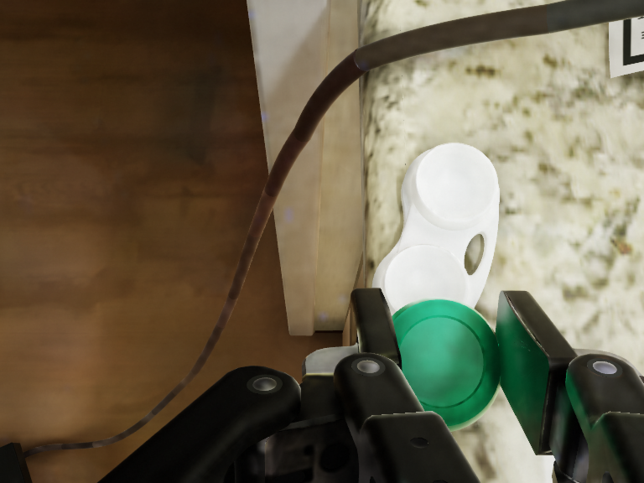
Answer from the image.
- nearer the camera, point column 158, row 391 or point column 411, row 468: point column 411, row 468
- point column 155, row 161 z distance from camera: 1.126 m
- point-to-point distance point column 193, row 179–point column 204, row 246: 0.115 m
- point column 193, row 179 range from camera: 1.117 m
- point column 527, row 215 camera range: 0.223 m
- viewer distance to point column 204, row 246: 1.083 m
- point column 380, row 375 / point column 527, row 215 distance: 0.120 m
